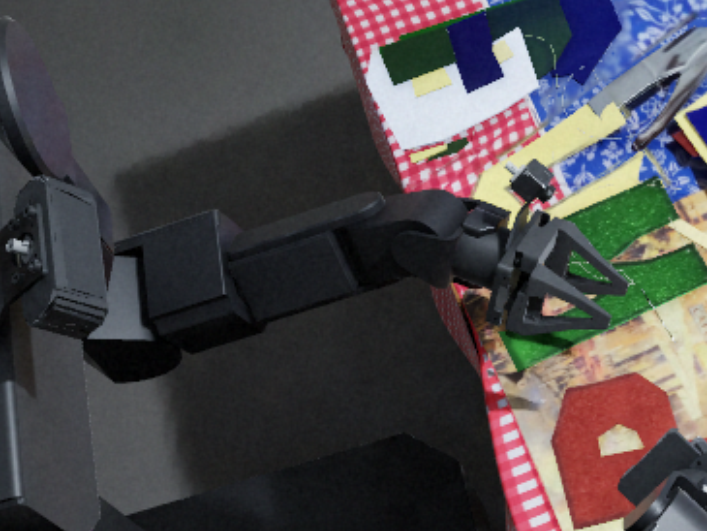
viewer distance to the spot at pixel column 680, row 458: 0.99 meters
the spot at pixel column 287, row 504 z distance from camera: 1.83 meters
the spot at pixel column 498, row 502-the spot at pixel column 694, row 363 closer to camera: The spot at pixel column 694, row 363
